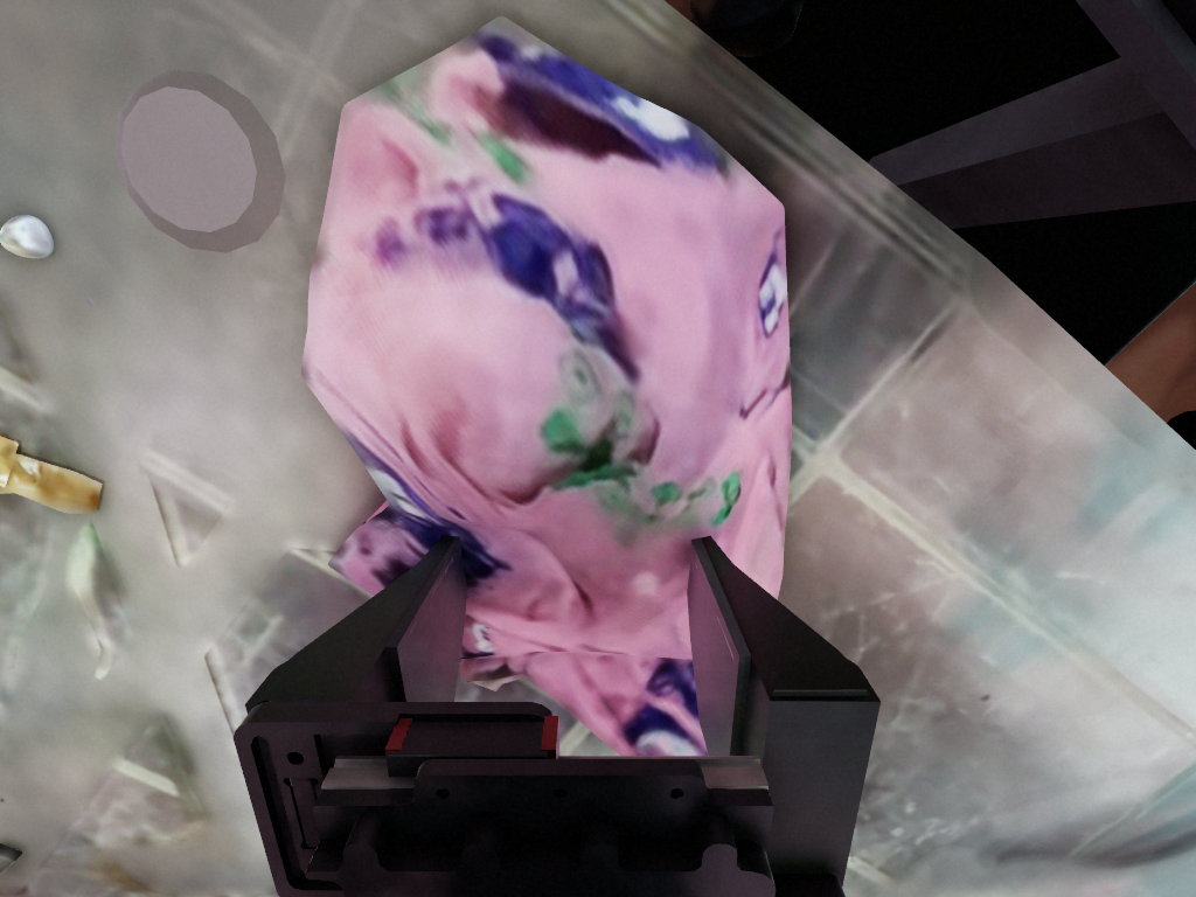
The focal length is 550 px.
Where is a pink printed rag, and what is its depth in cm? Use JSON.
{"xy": [553, 298], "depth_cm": 14.4}
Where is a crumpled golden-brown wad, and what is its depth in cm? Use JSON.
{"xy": [21, 468], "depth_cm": 19.4}
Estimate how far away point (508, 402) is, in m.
0.145
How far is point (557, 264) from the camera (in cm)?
14.3
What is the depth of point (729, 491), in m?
0.171
